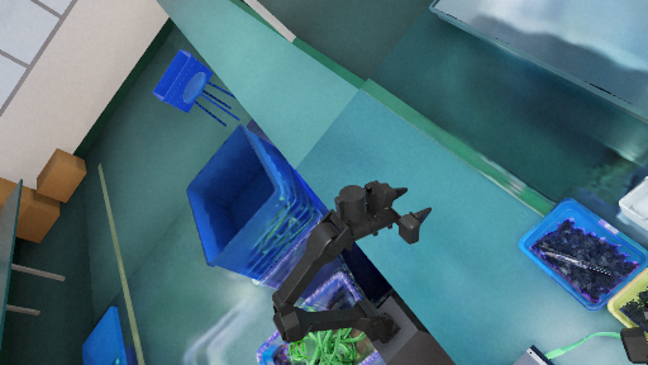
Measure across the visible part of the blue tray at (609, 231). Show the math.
True span ~ 17.7 cm
Edges: (558, 282), (609, 224)
Span in the image = sqrt((609 - 558)**2 + (282 - 224)**2) = 77 px
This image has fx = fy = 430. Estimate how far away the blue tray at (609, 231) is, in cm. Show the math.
Distance = focal length * true span / span in the image = 430 * 17.7 / 77 = 98.8 cm
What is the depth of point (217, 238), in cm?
208.2
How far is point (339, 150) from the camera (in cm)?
173.7
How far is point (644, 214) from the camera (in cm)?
97.7
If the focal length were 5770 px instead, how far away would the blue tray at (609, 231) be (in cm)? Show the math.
Distance = focal length * true span / span in the image = 5770 * 17.7 / 77 = 1326.4 cm
